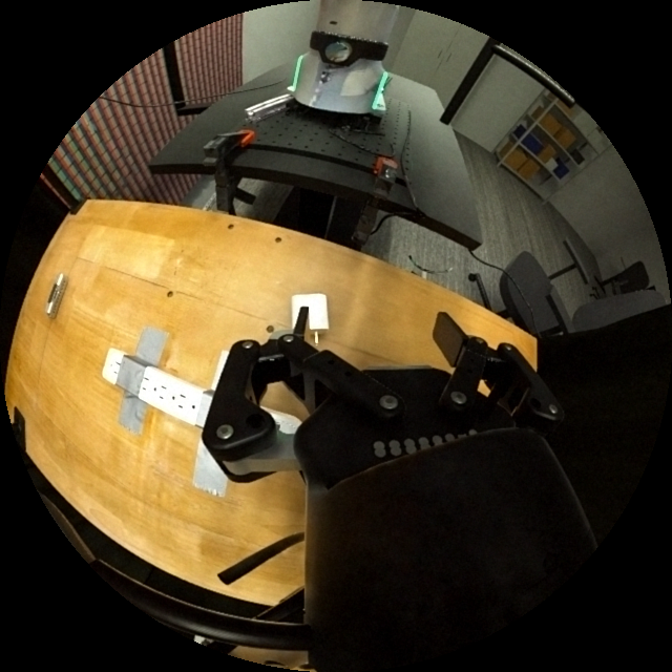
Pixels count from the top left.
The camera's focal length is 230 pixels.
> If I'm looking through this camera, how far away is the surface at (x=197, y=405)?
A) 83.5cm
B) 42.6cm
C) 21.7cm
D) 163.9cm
C) 21.7cm
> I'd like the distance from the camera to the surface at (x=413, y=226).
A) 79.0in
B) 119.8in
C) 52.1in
C) 52.1in
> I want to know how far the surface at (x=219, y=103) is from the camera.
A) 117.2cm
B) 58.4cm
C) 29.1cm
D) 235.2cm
C) 29.1cm
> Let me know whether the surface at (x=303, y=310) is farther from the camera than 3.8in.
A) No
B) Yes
B) Yes
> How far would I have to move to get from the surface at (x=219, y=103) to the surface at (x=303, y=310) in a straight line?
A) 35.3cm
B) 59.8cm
B) 59.8cm
